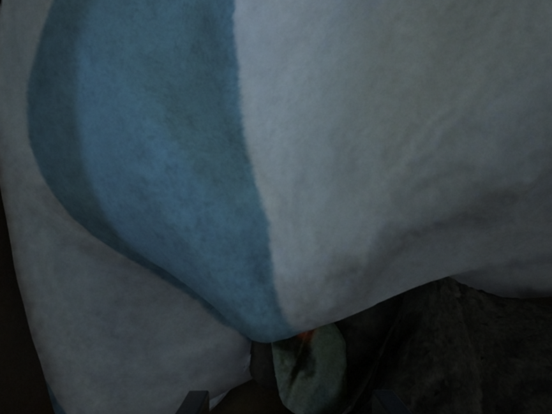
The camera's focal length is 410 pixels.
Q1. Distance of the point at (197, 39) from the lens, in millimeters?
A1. 151 millimeters

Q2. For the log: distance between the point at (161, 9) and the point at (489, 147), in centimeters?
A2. 12.1 centimeters

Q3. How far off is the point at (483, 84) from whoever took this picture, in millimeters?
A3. 86 millimeters

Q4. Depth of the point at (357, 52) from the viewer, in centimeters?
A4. 12.1 centimeters

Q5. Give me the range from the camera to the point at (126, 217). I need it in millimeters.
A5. 136 millimeters

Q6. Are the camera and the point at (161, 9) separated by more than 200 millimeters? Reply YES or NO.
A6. NO

